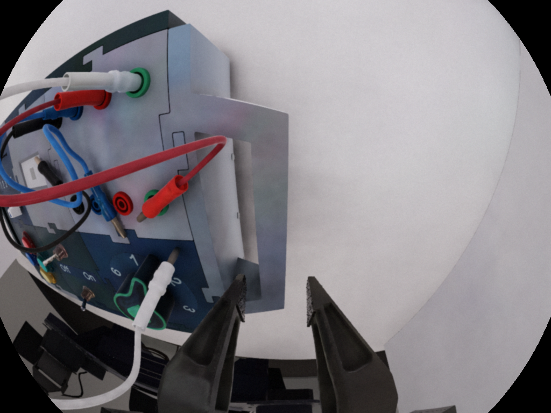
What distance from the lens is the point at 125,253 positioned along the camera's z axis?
104mm

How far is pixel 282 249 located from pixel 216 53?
11.2 cm

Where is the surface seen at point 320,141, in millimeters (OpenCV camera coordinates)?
(36, -51, 152)

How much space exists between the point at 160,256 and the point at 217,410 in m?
0.090

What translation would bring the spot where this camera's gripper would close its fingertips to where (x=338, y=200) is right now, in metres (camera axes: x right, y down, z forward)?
(0.056, -0.047, 0.066)

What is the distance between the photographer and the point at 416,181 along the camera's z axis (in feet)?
0.547

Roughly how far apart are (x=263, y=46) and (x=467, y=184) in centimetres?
26.0

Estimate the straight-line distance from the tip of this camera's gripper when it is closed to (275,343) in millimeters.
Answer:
287

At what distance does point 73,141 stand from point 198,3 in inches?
5.33

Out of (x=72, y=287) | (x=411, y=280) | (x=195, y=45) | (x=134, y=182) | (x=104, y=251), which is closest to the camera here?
(x=195, y=45)

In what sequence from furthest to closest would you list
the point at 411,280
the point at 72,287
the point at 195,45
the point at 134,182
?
the point at 411,280
the point at 72,287
the point at 134,182
the point at 195,45

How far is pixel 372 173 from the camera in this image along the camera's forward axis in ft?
0.539

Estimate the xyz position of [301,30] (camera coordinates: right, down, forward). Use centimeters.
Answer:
(1.9, -13.0, 11.0)

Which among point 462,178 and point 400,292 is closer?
point 462,178

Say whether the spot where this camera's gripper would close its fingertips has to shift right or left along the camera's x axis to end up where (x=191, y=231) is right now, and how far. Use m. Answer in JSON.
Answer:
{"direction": "left", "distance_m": 0.042}

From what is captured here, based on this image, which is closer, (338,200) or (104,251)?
(104,251)

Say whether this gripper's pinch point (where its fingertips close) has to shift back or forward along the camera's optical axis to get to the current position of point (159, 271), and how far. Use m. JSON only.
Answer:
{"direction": "back", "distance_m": 0.033}

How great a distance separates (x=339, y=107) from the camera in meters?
0.139

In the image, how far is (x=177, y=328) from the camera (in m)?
0.147

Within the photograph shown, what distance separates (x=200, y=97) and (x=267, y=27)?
10.2 cm

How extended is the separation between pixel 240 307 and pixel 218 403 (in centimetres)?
5.6

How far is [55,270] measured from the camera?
127 millimetres

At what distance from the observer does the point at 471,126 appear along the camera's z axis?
134 mm

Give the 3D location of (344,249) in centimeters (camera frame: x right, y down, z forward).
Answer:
(7.2, 4.5, 20.4)

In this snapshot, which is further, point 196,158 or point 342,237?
point 342,237

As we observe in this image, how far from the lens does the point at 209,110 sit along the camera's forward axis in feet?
0.227

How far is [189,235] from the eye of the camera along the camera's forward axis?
0.316 ft
